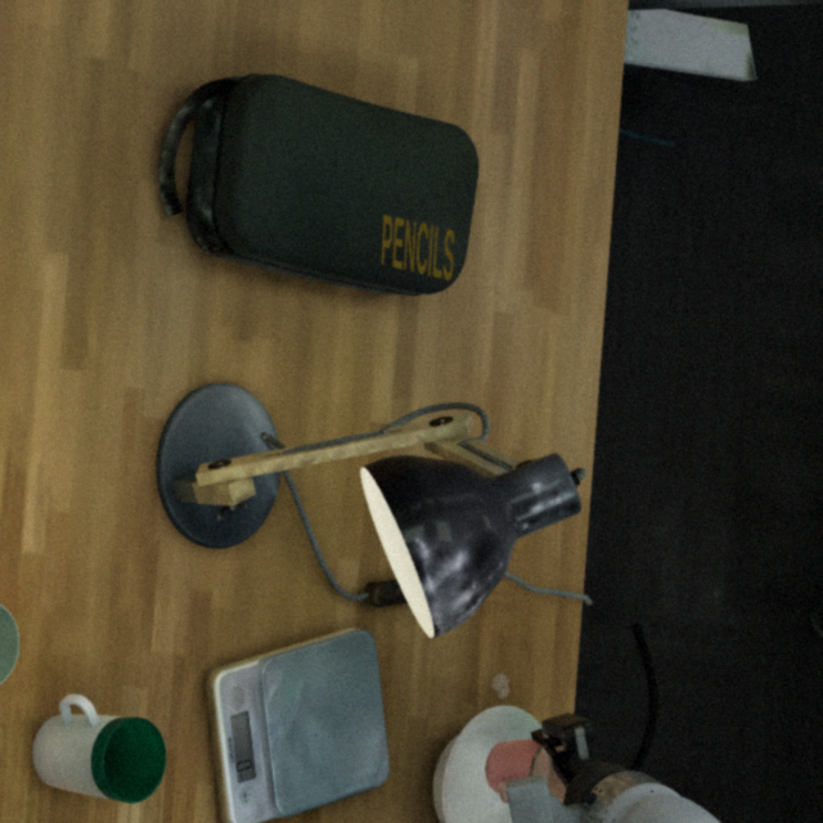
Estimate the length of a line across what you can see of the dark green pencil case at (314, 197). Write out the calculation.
Real size ≈ 17.0 cm
Opposite edges: (295, 277), (341, 94)
Size in pixels = √((341 − 295)² + (277 − 94)²) = 189 px
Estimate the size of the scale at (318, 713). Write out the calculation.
Real size ≈ 15.6 cm
Opposite edges: (277, 649), (319, 807)
Size in pixels = √((319 − 277)² + (807 − 649)²) = 163 px
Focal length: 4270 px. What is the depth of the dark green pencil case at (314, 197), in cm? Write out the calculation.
Distance from the camera = focal length × real size ÷ size in pixels = 4270 × 17.0 ÷ 189 = 384.1 cm
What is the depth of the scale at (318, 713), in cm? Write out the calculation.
Distance from the camera = focal length × real size ÷ size in pixels = 4270 × 15.6 ÷ 163 = 408.7 cm
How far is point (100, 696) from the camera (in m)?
3.793
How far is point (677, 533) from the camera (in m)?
5.400
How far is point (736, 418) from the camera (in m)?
5.468
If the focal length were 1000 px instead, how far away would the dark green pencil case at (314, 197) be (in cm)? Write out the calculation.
Distance from the camera = focal length × real size ÷ size in pixels = 1000 × 17.0 ÷ 189 = 89.9 cm
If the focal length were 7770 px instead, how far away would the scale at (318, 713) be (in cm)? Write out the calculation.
Distance from the camera = focal length × real size ÷ size in pixels = 7770 × 15.6 ÷ 163 = 743.6 cm
